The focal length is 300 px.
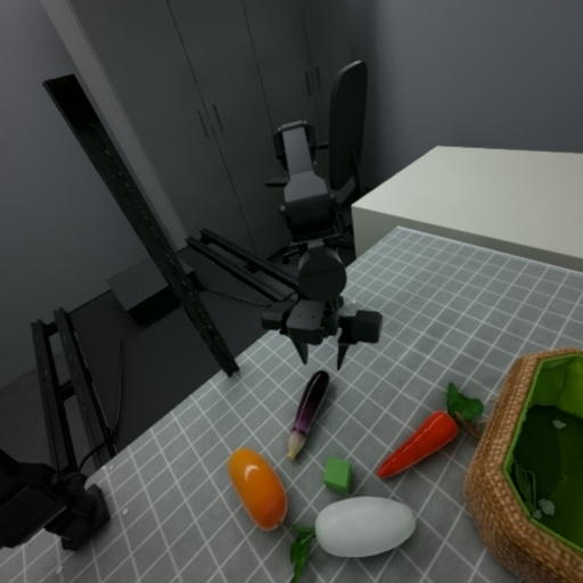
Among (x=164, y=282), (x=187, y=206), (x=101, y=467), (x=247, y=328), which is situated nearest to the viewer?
(x=101, y=467)

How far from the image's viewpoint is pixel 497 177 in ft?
3.475

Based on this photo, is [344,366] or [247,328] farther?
[247,328]

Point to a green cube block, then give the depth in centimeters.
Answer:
[333,478], 43.1 centimeters

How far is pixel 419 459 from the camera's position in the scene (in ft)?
1.448

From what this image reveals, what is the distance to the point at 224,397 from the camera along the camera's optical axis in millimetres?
615

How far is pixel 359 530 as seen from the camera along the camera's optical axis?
14.34 inches

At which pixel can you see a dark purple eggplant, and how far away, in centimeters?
(320, 377), 55.8 centimeters

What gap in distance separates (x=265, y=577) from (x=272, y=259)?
206.6 cm

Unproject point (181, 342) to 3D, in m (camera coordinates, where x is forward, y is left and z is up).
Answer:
(0.819, 0.302, -0.139)

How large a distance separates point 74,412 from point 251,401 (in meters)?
1.580

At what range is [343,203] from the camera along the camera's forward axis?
177.5 cm

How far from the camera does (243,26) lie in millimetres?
1574

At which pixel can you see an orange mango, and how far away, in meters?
(249, 465), 0.444 meters

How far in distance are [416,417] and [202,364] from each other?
1.624ft

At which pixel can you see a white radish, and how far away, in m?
[379,519], 0.368 m

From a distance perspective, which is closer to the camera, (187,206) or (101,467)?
(101,467)

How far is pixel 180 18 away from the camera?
1390mm

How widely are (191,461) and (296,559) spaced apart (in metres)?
0.238

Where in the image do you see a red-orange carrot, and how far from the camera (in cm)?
(428, 437), 44.3 cm

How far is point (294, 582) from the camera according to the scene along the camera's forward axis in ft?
1.230

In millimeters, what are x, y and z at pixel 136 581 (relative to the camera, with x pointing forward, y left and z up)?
(421, 219, -409)
